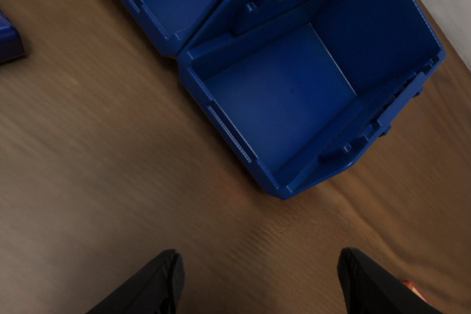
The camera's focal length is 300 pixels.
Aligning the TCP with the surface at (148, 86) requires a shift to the left.
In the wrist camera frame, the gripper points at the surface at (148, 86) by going up.
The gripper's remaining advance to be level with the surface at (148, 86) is 4.7 in.
